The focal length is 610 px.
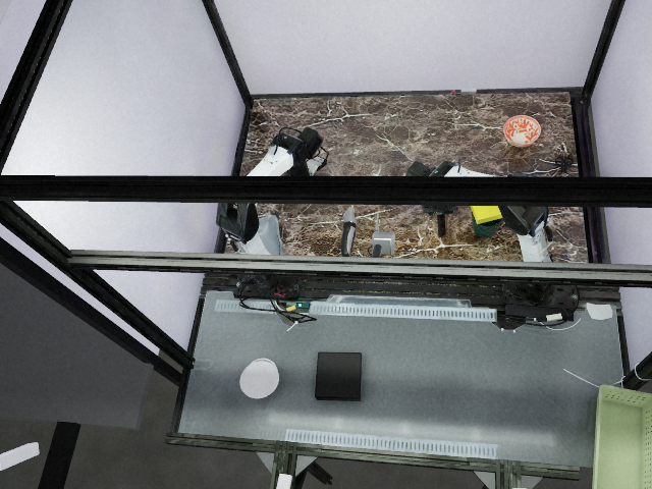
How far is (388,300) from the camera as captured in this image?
1.80m

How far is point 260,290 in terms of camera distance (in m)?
1.84

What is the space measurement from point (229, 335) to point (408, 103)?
3.287 ft

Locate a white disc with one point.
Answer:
(267, 377)

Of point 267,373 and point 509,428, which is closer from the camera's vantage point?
point 509,428

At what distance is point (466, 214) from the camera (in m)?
1.90

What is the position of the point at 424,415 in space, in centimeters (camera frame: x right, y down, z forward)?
(26.3, 45.7, 163.7)

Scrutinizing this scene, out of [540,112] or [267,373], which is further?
[540,112]

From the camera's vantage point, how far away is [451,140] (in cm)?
203.2

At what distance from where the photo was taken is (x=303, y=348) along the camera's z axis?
177.3cm

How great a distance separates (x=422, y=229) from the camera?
6.220 ft

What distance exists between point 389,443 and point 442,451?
5.44 inches

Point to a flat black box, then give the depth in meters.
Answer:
[346,381], 1.673 meters

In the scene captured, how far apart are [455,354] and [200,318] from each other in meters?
0.77

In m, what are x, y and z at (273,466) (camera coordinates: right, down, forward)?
(-0.139, 0.588, 1.622)

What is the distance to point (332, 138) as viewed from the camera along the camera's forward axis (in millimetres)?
2110

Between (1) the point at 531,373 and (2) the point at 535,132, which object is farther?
(2) the point at 535,132

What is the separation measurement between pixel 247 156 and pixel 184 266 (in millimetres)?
1055

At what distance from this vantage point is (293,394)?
1.72m
